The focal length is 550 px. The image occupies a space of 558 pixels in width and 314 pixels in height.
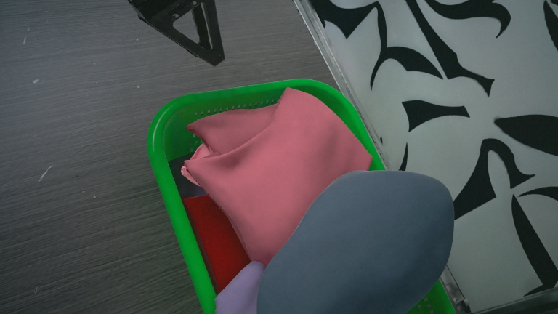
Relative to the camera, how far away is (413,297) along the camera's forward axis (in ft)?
1.695

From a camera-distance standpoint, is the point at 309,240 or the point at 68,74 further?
the point at 68,74

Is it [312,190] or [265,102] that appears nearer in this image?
[312,190]

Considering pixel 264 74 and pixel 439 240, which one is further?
pixel 264 74

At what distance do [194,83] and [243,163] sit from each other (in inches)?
9.13

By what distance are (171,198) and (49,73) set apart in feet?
0.800

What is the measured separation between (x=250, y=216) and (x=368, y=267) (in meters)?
0.112

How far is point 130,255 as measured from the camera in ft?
1.910

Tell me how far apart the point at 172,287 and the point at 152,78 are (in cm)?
26.7

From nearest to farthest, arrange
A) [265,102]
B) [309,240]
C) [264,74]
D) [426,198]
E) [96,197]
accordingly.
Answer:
[309,240] < [426,198] < [96,197] < [265,102] < [264,74]

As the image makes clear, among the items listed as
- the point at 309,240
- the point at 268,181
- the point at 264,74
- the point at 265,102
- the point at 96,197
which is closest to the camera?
the point at 309,240

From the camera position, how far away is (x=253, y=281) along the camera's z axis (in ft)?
1.603

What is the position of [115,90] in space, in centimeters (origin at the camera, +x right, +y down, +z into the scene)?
(-19.9, -8.1, 66.4)

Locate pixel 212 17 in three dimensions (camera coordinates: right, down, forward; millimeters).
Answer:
(-61, -128, 505)

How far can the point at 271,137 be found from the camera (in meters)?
0.553

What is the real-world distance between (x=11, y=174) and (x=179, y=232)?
201 mm

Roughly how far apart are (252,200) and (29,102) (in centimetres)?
29.9

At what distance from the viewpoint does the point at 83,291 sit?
1.798ft

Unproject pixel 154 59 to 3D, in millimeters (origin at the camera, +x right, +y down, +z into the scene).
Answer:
(-161, -126, 708)

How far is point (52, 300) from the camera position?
0.533m

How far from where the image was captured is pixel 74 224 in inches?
22.58

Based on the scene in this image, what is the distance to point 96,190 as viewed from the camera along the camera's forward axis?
0.599 meters

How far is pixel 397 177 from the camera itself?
21.73 inches
